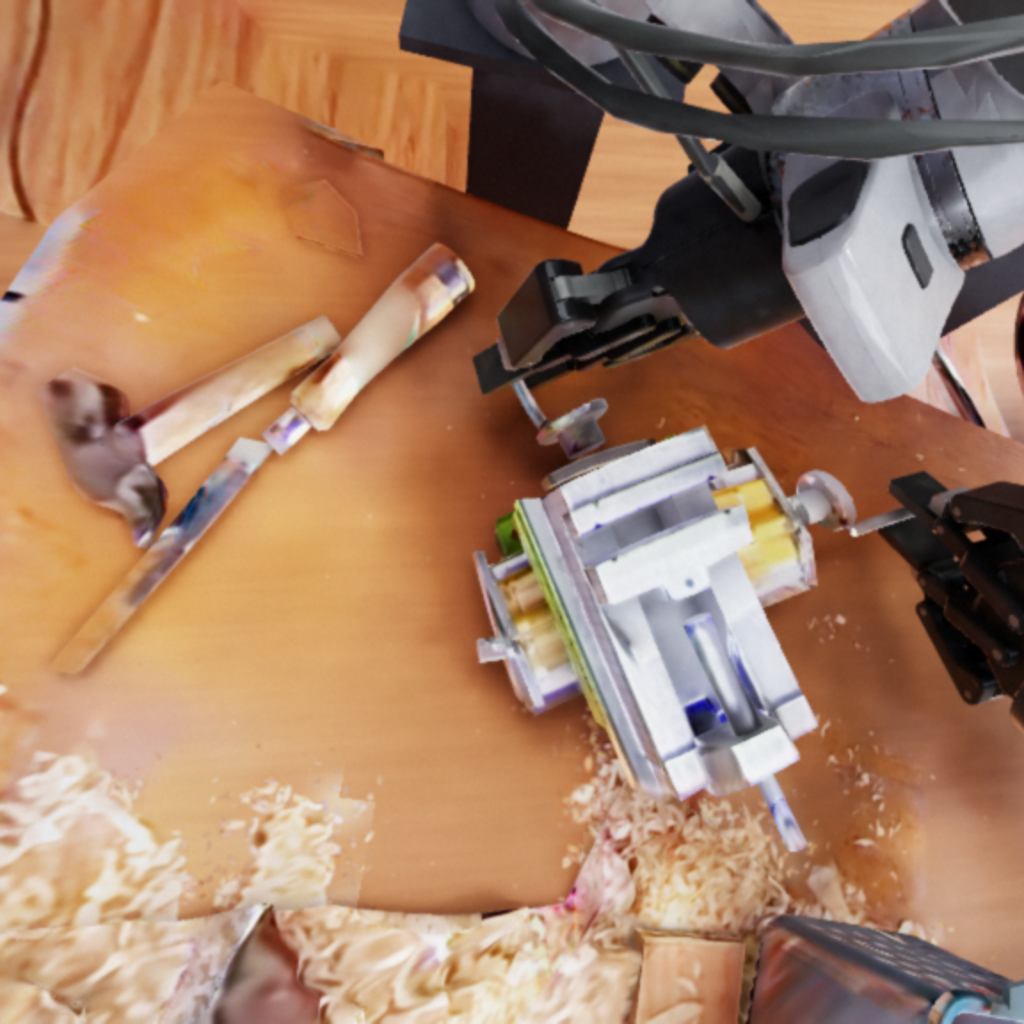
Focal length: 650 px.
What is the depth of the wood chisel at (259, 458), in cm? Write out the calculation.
Actual span ≈ 32.5 cm
Edges: (49, 670), (459, 259)
Apparent span = √((459 - 49)² + (670 - 259)²) = 581 px
Depth = focal length · actual span / apparent span = 650 · 32.5 / 581 = 36.4 cm
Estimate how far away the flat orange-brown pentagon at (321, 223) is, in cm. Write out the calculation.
Actual span ≈ 4.1 cm
Edges: (293, 229), (357, 216)
Apparent span = √((357 - 293)² + (229 - 216)²) = 65 px
Depth = focal length · actual span / apparent span = 650 · 4.1 / 65 = 41.0 cm
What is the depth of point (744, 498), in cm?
37.8
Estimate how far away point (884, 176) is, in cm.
19.3
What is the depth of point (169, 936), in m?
0.340
